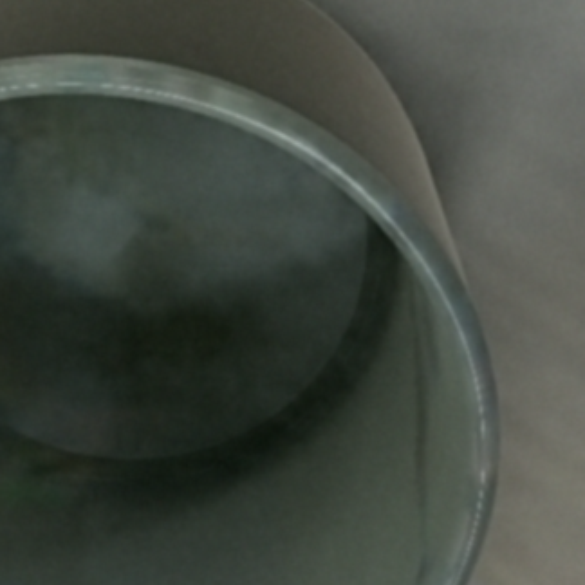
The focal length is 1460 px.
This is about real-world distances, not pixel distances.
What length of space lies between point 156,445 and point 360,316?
0.078 feet

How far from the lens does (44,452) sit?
0.143 meters

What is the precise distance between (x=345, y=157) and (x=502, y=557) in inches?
3.05

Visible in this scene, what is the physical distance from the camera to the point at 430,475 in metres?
0.113

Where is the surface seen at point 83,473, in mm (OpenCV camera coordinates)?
(-20, 17, 144)

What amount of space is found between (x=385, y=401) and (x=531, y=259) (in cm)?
2.4

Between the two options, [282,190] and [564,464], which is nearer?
[282,190]

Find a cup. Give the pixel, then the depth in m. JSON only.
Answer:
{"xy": [92, 349], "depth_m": 0.139}

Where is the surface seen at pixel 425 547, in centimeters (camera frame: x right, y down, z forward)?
(1.0, 1.8, 10.9)

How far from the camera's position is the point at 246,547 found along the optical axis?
0.434ft

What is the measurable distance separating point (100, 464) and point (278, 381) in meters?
0.019

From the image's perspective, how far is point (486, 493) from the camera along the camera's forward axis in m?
0.102

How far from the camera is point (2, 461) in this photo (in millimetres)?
141

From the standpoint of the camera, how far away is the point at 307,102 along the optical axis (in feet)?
0.314

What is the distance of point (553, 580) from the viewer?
0.523 ft

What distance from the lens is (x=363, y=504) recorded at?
4.89 inches
